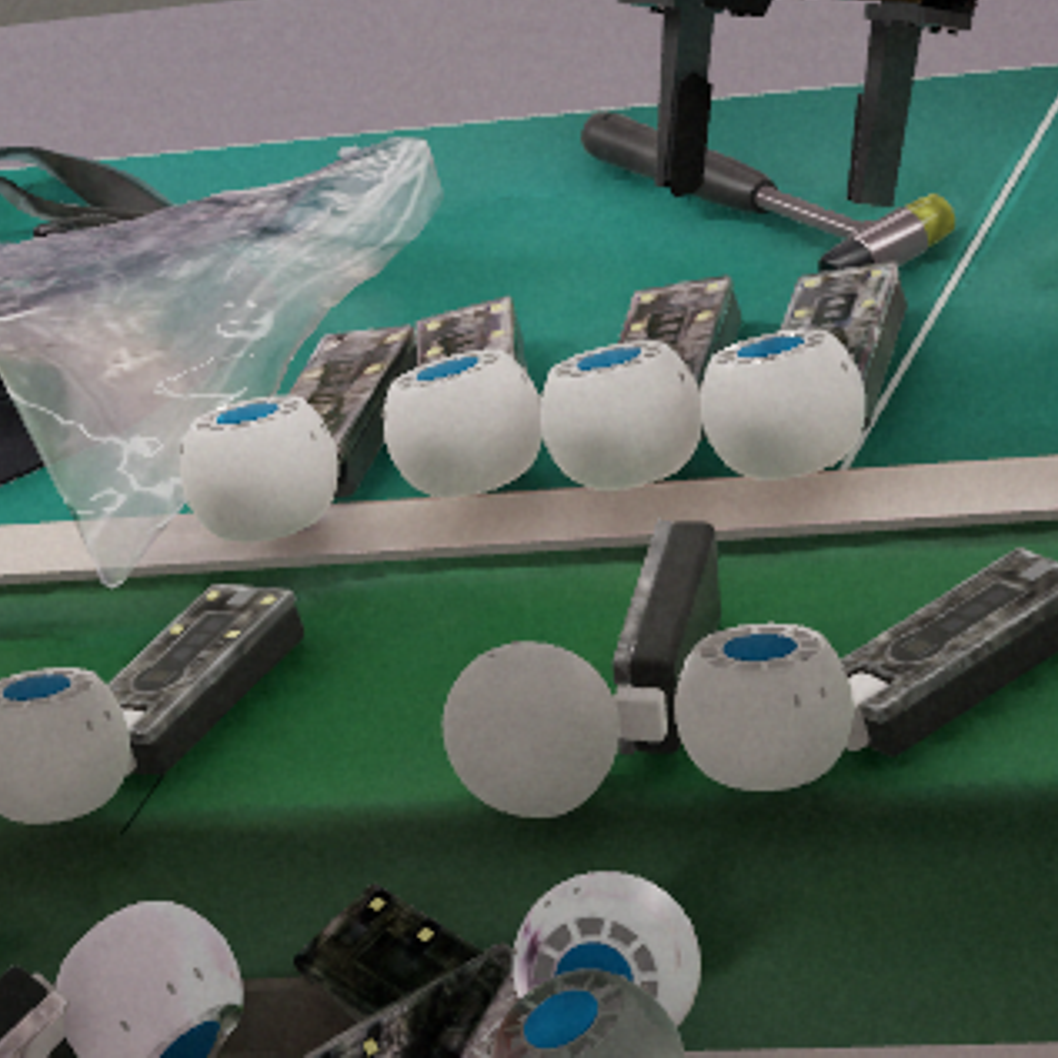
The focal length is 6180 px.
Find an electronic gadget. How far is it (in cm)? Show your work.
Position in the image: (785, 412)
Edge pixels: (781, 331), (868, 426)
Apparent size = sqrt((868 - 781)^2 + (426 - 331)^2) = 129 px
Physical size ≈ 5.4 cm
Depth = focal length * physical size / apparent size = 6180 * 5.4 / 129 = 258.7 cm
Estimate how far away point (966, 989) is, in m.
2.125
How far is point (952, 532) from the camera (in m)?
2.409
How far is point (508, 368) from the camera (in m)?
2.500
